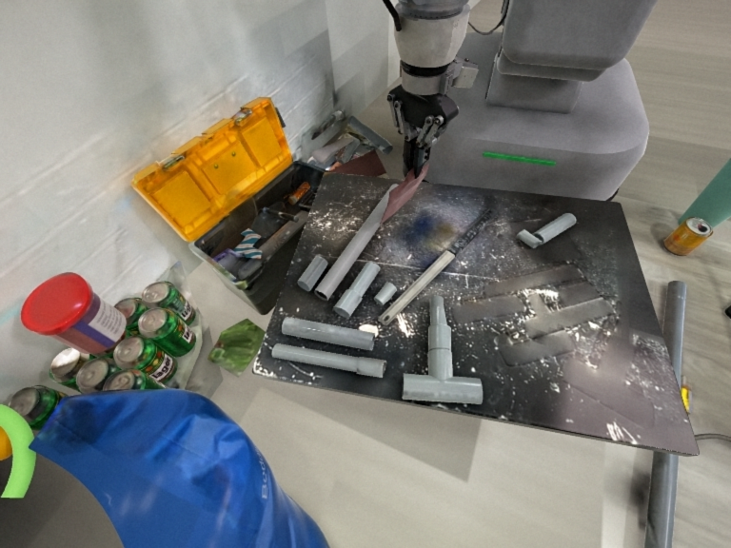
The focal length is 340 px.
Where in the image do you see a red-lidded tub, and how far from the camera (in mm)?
(94, 323), 568 mm

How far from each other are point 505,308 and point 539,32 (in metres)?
0.46

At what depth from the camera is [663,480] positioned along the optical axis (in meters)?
0.57

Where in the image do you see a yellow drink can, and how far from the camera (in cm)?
(700, 233), 81.2 cm

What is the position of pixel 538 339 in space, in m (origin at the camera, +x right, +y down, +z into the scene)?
(0.263, 0.099, 0.512)

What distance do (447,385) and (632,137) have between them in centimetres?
72.8

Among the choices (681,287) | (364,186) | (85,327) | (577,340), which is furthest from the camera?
(681,287)

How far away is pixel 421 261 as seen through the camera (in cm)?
60.2

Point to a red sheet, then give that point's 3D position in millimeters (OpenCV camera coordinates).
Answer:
[410,186], at (73, -140, 539)

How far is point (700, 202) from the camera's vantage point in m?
0.86

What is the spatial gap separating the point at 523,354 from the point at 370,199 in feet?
1.33

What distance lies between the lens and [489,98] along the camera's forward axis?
0.80 metres

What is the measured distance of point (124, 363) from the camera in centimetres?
59.8

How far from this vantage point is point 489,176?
0.83m

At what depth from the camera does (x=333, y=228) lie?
2.142 ft

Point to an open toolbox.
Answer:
(253, 146)

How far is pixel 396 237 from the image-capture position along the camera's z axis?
635 millimetres

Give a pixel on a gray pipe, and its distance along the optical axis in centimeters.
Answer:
(349, 304), 52.8 centimeters

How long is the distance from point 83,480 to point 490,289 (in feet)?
2.00

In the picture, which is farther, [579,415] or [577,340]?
[577,340]

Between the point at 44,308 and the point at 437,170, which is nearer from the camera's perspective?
the point at 44,308

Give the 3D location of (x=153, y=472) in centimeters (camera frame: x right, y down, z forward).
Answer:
(-25.9, 24.3, 41.2)
